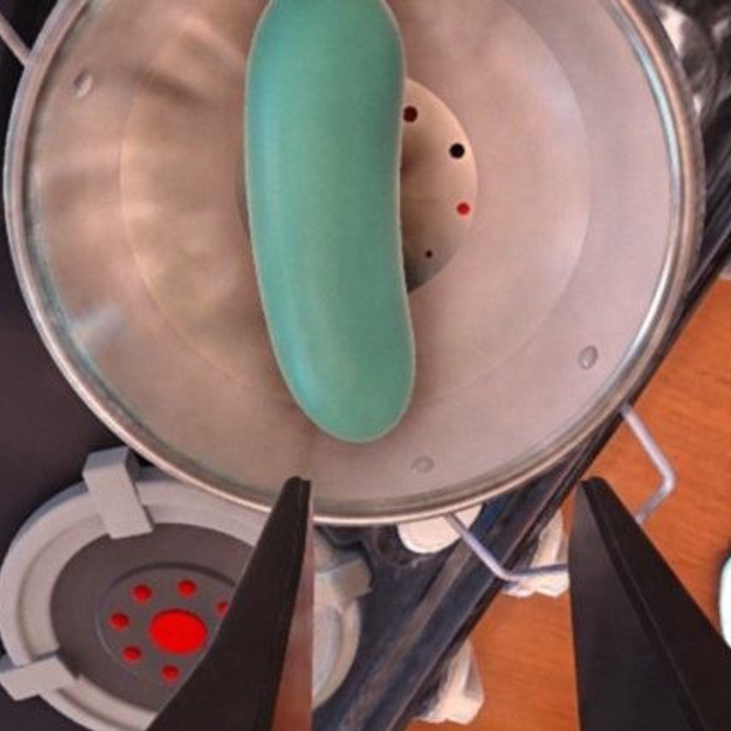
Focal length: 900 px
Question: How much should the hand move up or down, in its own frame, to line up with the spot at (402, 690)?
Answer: 4.1 inches down

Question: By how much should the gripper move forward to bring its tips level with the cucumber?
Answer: 1.5 inches

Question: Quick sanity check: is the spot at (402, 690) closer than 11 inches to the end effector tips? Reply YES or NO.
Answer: YES

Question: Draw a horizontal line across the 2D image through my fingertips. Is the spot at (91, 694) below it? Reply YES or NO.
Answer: YES

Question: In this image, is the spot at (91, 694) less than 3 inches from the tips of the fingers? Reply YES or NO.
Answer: NO

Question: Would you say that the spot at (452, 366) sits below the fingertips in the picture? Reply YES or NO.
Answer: NO

